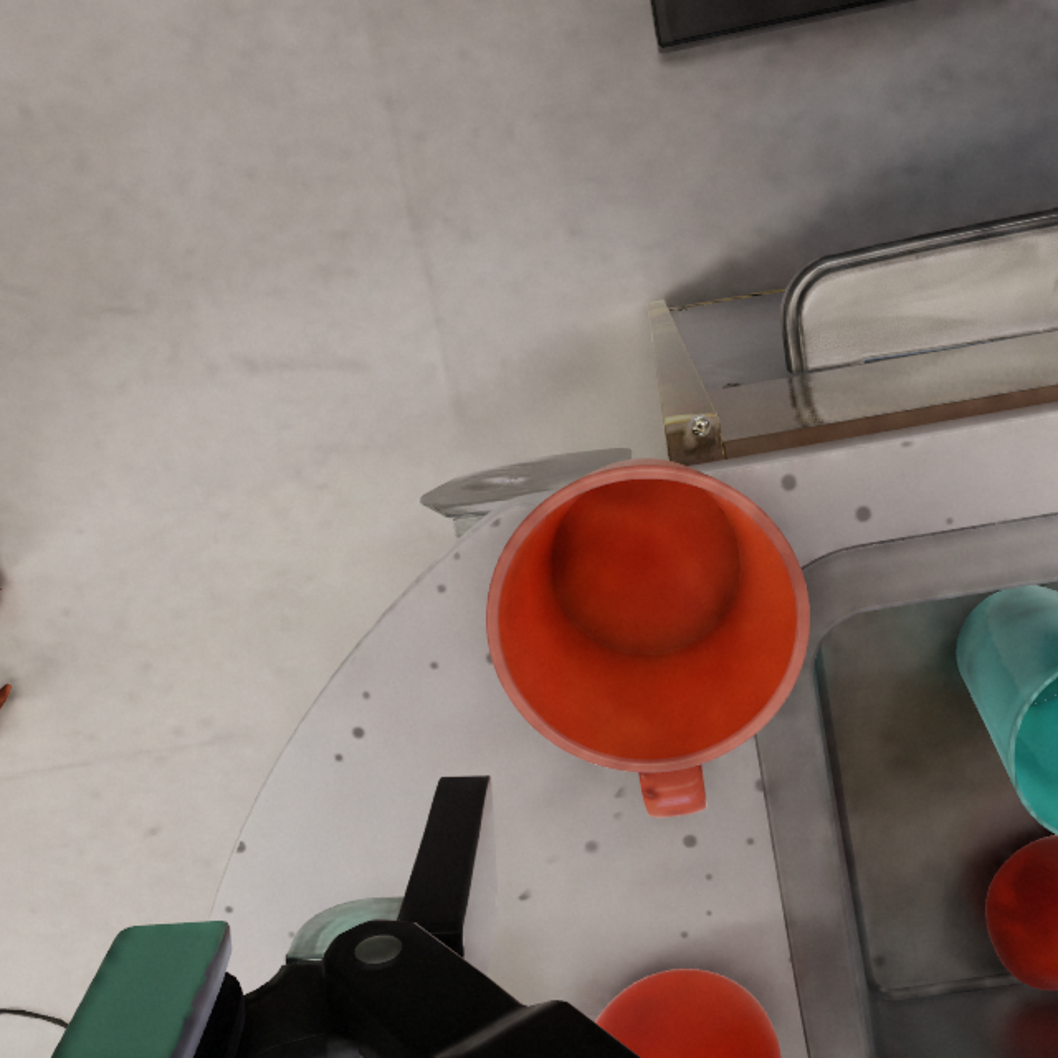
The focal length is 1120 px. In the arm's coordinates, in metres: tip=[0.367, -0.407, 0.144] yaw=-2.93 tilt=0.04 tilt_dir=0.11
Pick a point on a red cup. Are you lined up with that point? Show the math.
Red cup: at (648, 582)
Where the gripper would land: (743, 635)
Error right in the picture ≈ -0.020 m
Error up in the picture ≈ 0.007 m
Picture right, in the arm's axes = (cos(yaw), sin(yaw)) = (cos(-2.93), sin(-2.93)) = (-0.978, -0.210)
Picture up, in the arm's axes = (-sin(yaw), cos(yaw)) = (0.210, -0.978)
Move = error right × picture right + error up × picture up = -0.020 × (-0.978, -0.210) + 0.007 × (0.210, -0.978) = (0.021, -0.003) m
Target = tip + move = (0.367, -0.407) + (0.021, -0.003) = (0.388, -0.410) m
Distance to move = √(0.021² + (-0.003)²) = 0.021 m
Lined up (within 0.02 m)? 0.021 ≥ 0.02, so no
